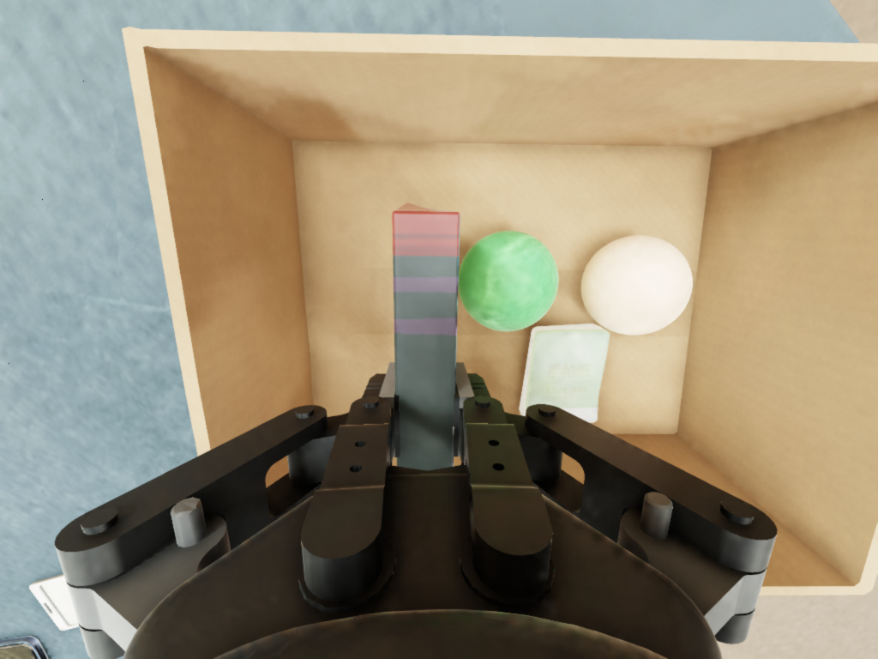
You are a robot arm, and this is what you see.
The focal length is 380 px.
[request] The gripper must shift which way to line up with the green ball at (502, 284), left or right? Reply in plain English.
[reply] Hmm, right.
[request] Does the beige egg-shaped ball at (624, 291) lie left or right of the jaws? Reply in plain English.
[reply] I'm going with right.
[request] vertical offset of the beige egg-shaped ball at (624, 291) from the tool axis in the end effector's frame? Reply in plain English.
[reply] Should be 2.9 centimeters up.
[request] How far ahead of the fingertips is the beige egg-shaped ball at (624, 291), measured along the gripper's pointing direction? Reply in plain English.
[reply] I'd say 6.9 centimeters.
